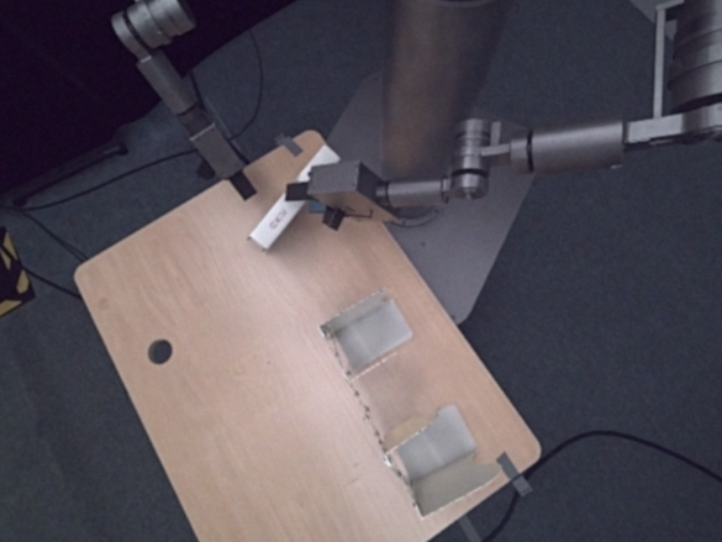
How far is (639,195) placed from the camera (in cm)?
142.3

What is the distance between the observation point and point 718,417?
1238 mm

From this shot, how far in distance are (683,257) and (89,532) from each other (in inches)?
86.33

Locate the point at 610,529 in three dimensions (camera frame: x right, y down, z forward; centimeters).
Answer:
(75.9, 78.8, 117.4)

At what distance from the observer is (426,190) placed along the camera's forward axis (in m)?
0.533

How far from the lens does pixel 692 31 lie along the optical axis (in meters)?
0.377

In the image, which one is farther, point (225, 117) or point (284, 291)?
point (225, 117)

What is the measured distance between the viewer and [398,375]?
73.1 centimetres

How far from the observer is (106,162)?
1.527 metres

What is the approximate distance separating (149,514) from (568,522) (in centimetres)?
131.5

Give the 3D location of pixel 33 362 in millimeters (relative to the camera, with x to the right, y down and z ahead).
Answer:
(-1159, 323, 1349)

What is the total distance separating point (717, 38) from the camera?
14.29 inches

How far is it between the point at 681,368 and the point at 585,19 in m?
1.415

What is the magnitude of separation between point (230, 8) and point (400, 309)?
1.453m

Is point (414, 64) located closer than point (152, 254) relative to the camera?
Yes

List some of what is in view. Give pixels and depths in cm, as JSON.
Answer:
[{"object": "expandable metal book stand", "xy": [437, 445], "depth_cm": 69.9}, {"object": "white hardcover book", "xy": [273, 221], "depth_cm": 65.7}]

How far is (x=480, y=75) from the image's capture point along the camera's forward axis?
1.700 feet

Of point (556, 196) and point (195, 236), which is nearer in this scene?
point (195, 236)
